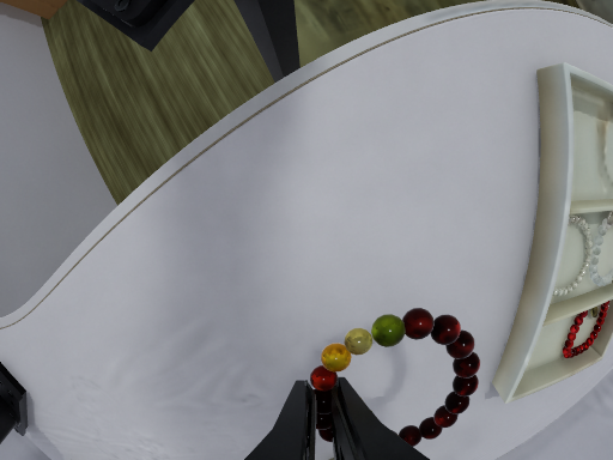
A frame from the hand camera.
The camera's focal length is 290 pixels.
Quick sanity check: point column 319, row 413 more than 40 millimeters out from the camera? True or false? True
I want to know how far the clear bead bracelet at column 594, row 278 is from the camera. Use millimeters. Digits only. 139
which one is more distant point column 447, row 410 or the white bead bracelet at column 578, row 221 white bead bracelet at column 578, row 221
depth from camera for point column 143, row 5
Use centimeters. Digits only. 8.9
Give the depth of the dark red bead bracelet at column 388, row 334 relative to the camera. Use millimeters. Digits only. 78
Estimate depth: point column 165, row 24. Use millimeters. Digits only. 106
